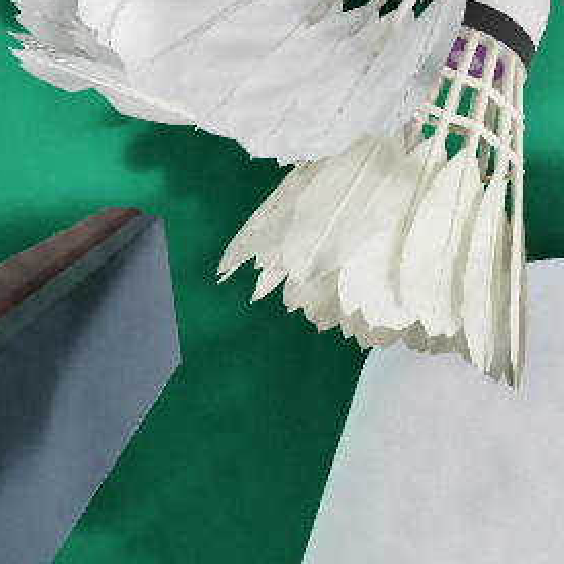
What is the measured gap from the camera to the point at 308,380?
26.3 centimetres

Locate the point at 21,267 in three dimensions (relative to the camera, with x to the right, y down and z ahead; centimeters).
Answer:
(-2.4, -0.1, 8.2)

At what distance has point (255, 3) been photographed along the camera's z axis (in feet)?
0.46

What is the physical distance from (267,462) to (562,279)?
13.5cm

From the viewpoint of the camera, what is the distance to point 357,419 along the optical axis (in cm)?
19.4

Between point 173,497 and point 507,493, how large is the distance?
18.8 cm

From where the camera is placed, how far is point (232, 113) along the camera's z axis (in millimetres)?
130

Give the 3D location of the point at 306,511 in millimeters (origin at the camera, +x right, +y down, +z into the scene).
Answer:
(9, 89, 307)

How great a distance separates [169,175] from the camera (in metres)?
0.22

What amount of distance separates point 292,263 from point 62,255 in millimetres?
62

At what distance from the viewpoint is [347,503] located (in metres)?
0.16

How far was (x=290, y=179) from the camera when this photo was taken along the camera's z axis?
0.540ft

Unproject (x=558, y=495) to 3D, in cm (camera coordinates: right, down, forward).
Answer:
(5.0, 3.8, 13.8)

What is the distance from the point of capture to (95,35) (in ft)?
0.47

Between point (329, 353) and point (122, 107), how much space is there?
0.11 meters

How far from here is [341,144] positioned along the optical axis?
11.9cm
